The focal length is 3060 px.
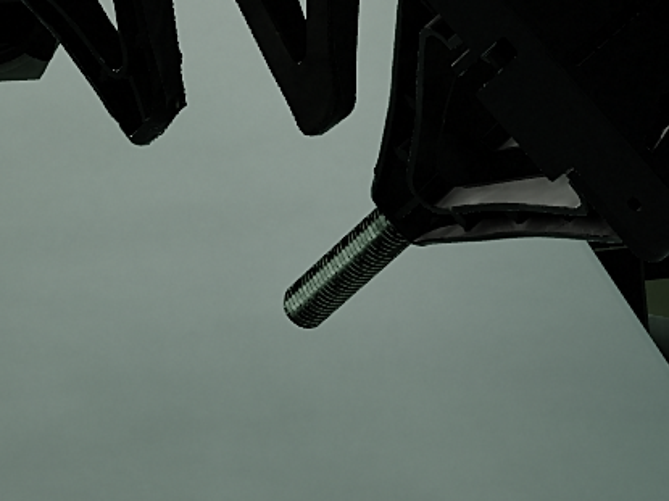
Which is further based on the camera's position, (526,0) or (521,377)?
(521,377)

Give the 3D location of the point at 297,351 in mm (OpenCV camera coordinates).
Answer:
(-12, 32, 973)

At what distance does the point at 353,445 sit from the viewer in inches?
35.99

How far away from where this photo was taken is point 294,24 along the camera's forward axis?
0.626 meters

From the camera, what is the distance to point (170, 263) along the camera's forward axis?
40.87 inches

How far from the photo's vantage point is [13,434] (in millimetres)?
928

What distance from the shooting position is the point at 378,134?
44.75 inches

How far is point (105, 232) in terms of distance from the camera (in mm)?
1063

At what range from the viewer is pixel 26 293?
1020 mm

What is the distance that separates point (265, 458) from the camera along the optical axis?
35.77 inches

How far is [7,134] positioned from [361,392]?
25.8 cm

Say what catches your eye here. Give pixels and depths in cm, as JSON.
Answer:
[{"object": "small silver bolt", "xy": [323, 282], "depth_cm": 59.2}]

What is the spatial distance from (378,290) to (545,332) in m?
0.064

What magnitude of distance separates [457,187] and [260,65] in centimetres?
66.1

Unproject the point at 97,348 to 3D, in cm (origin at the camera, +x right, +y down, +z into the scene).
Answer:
(-7.6, 3.1, 98.0)

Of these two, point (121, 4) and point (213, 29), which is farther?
point (213, 29)

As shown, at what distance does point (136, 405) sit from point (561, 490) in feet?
0.463

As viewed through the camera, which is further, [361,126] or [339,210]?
[361,126]
